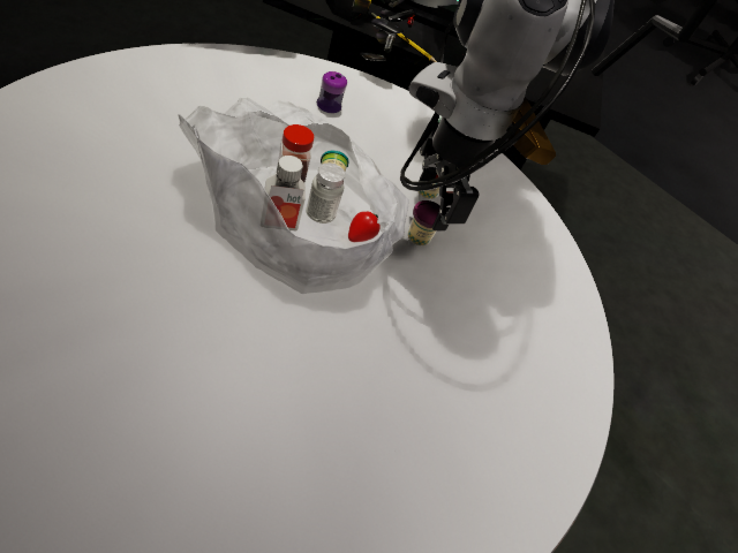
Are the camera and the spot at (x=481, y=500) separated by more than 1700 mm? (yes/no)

no

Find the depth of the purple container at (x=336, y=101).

About 1044 mm.

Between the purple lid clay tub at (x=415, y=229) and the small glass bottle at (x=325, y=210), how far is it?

138 mm or so.

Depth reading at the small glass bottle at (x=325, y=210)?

865 mm or so.

